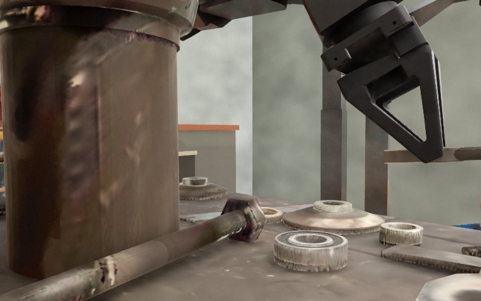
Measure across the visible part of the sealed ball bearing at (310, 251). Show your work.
True size: about 4.0 cm
Edges: (273, 251), (347, 251)
Size in pixels = 347 - 273 = 74 px
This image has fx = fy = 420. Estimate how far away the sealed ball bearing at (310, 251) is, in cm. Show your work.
Depth = focal length * true size / size in pixels = 420 * 4.0 / 74 = 22.7 cm
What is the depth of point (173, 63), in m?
0.241
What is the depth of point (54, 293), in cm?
15.7
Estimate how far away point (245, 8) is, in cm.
42.4
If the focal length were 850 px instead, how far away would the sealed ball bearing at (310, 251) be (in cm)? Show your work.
Depth = focal length * true size / size in pixels = 850 * 4.0 / 74 = 45.9 cm
